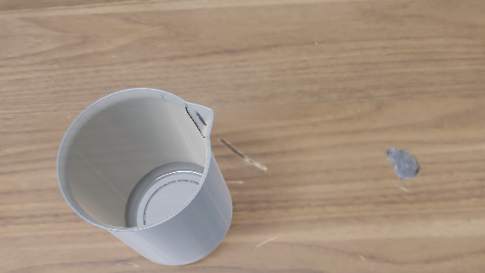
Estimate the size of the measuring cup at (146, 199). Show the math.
Actual size ≈ 10.2 cm
Edge pixels: (124, 89), (159, 263)
Size in the image = √((159 − 124)² + (263 − 89)²) = 177 px
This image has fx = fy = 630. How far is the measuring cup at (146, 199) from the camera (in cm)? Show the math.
Distance from the camera = focal length × actual size / size in the image = 630 × 10.2 / 177 = 36.3 cm
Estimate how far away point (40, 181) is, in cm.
41.4
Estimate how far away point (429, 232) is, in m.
0.39
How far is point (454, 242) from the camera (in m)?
0.39
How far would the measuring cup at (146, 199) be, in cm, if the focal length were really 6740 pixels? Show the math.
Distance from the camera = focal length × actual size / size in the image = 6740 × 10.2 / 177 = 388.4 cm
